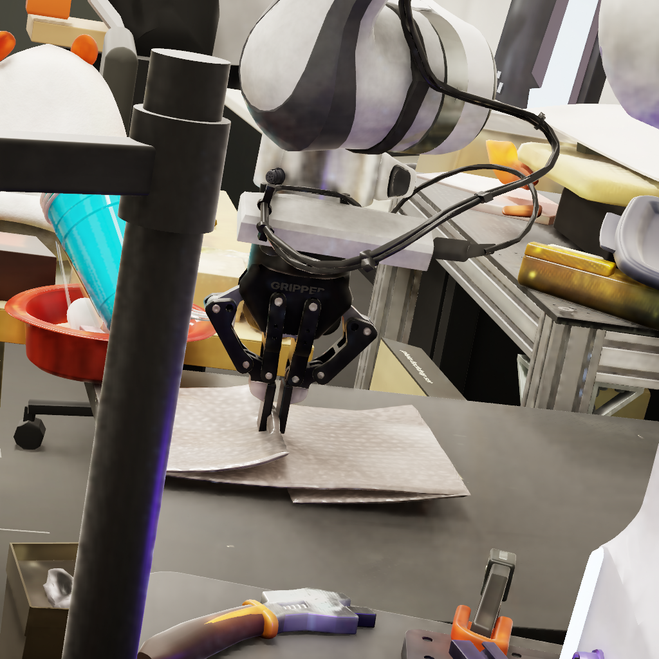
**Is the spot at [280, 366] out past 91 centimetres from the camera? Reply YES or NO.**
YES

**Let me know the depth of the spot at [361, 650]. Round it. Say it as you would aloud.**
Ninety-eight centimetres

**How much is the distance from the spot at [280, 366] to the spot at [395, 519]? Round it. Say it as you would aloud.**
Thirty-six centimetres

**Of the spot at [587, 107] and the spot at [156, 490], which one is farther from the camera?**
The spot at [587, 107]

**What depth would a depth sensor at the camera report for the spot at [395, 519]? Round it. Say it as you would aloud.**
One hundred twenty-four centimetres

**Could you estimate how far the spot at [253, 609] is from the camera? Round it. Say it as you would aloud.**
Ninety-six centimetres

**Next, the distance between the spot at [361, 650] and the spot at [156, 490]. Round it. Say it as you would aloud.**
Thirty centimetres

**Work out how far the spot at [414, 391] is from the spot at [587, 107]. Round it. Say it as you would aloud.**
Forty-five centimetres

